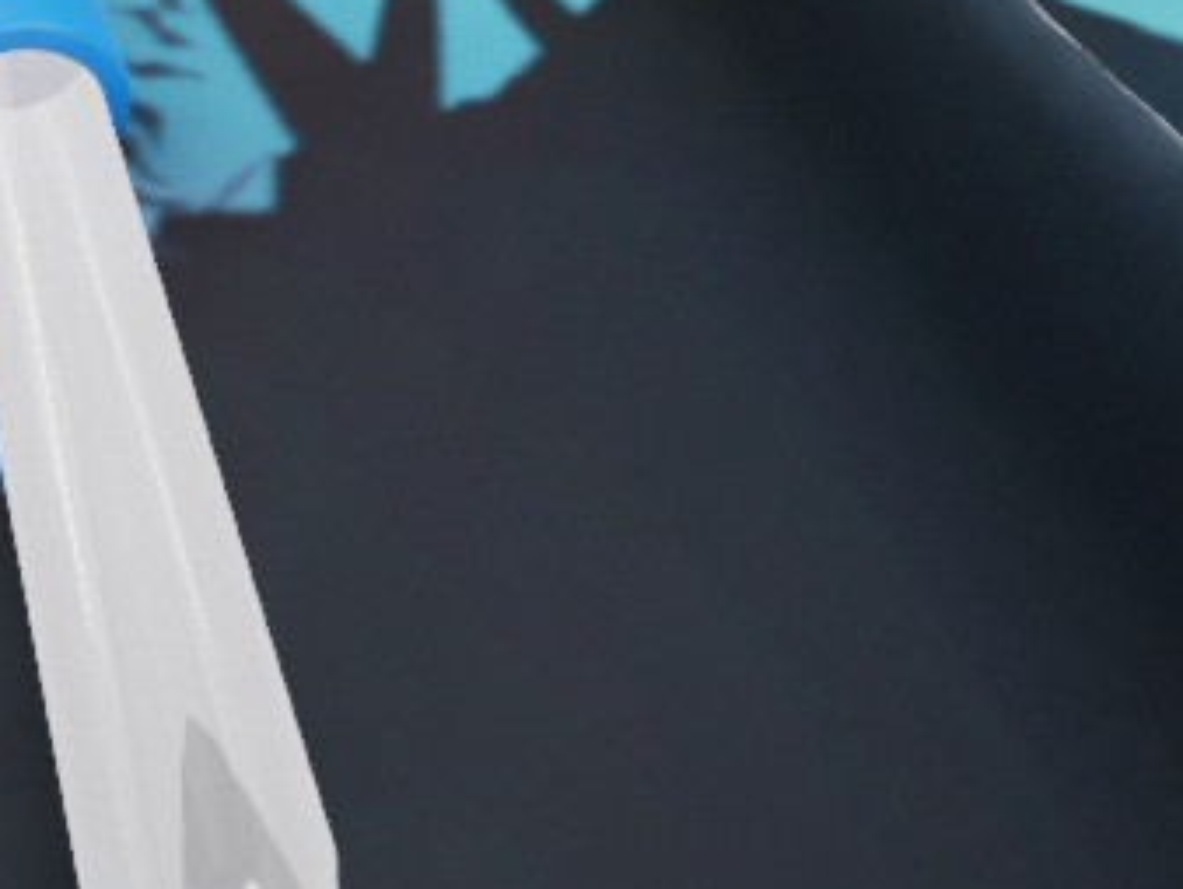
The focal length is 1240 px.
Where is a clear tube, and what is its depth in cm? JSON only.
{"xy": [159, 708], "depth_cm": 8.1}
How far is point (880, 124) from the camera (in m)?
0.12
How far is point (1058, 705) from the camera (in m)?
0.09
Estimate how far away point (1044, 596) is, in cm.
9.7
